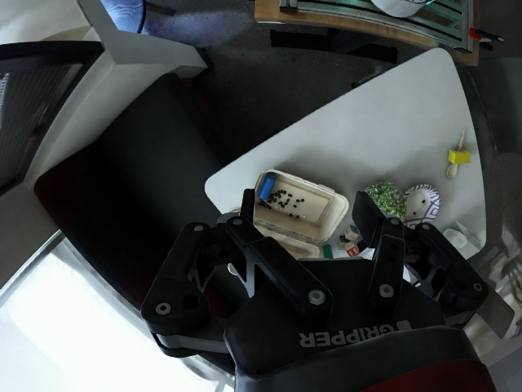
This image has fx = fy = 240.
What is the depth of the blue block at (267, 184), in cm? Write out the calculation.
True size ≈ 6.6 cm
Edges: (262, 199), (272, 174)
Size in the image = √((272 - 262)² + (199 - 174)²) = 27 px
Depth = focal length · true size / size in the image = 240 · 6.6 / 27 = 58.7 cm
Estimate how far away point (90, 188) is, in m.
0.826
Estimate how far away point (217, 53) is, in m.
1.114
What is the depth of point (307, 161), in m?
0.591
